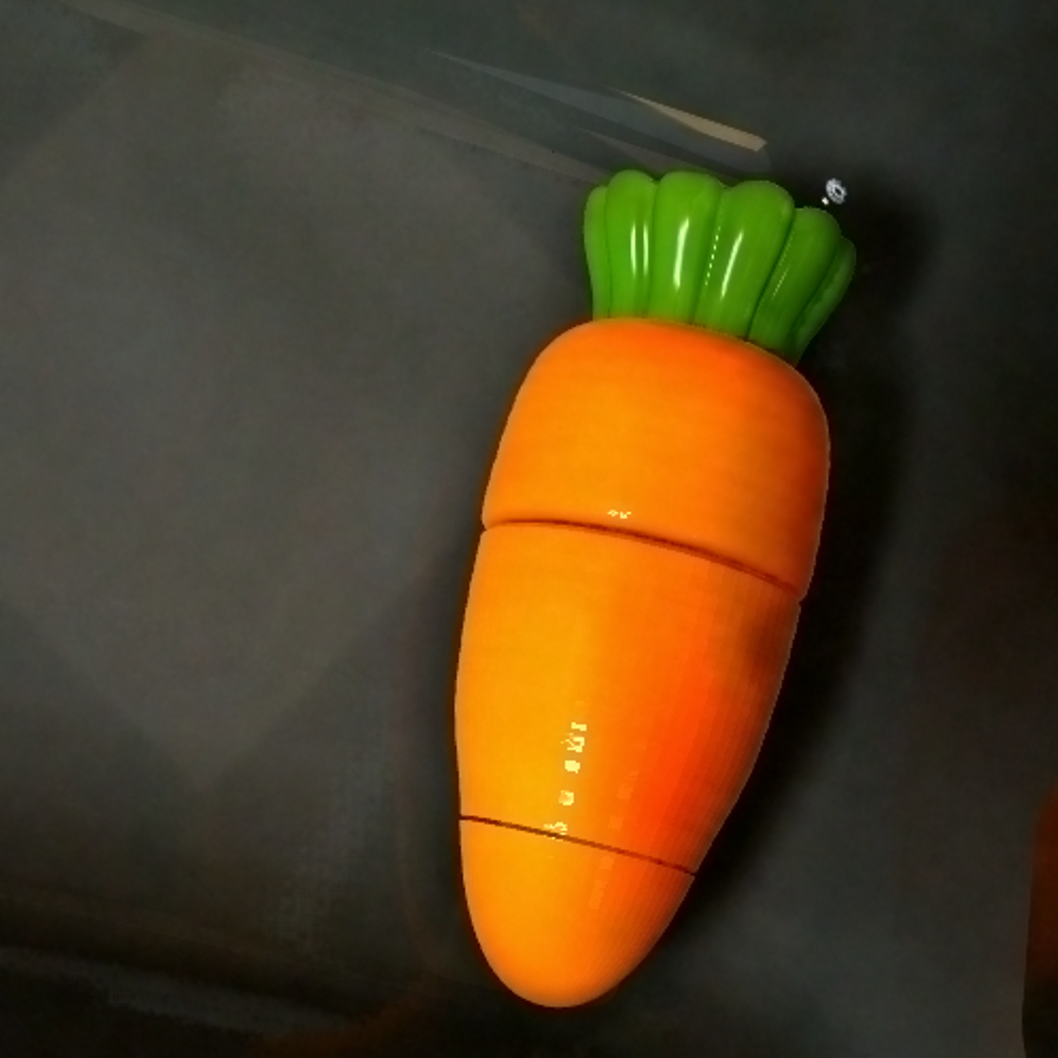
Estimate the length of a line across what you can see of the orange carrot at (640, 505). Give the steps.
Physical size ≈ 3.6 cm
Endpoints: (493, 470), (817, 548)
Size in the image = √((817 - 493)² + (548 - 470)²) = 333 px
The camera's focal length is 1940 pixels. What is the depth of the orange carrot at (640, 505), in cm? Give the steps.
Distance from the camera = focal length × physical size / size in the image = 1940 × 3.6 / 333 = 21.0 cm
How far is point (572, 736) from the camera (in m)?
0.194
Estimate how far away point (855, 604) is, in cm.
23.1
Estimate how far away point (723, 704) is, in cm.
19.8
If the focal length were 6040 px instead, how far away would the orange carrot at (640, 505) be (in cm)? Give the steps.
Distance from the camera = focal length × physical size / size in the image = 6040 × 3.6 / 333 = 65.3 cm
